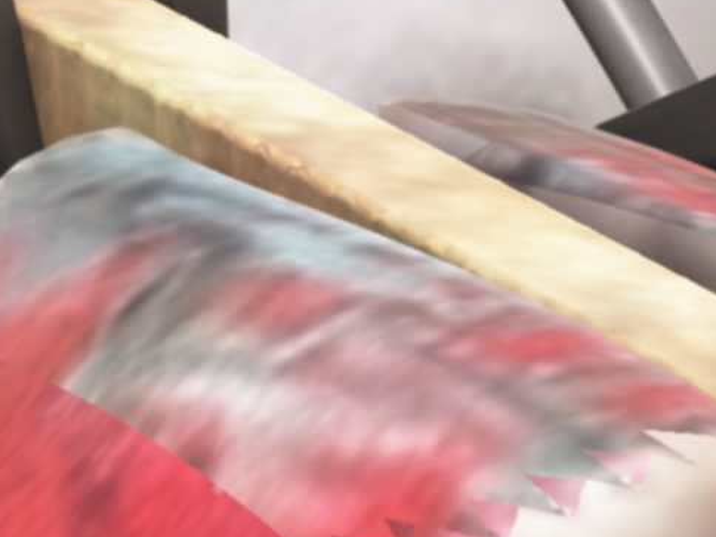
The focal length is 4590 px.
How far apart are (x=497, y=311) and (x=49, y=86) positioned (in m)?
0.097

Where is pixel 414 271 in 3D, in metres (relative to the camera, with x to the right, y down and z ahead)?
(0.004, 0.000, 0.360)

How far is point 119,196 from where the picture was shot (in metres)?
0.392

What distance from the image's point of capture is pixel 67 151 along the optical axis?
406mm

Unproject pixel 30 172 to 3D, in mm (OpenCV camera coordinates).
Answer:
(-29, -8, 404)

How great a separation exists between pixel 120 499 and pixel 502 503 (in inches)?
1.60

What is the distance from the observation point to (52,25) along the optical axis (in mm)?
435

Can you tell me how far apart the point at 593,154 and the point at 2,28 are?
0.066 m

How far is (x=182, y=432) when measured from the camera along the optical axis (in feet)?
1.161

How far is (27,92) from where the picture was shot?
1.441 ft

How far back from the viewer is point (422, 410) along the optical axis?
33.8 cm

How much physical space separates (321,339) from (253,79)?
7.2 cm

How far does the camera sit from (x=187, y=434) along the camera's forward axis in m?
0.353

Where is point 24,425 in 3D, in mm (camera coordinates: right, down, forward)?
(-27, 13, 373)

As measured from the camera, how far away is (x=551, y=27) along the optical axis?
1.636 meters

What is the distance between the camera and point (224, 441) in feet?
1.146
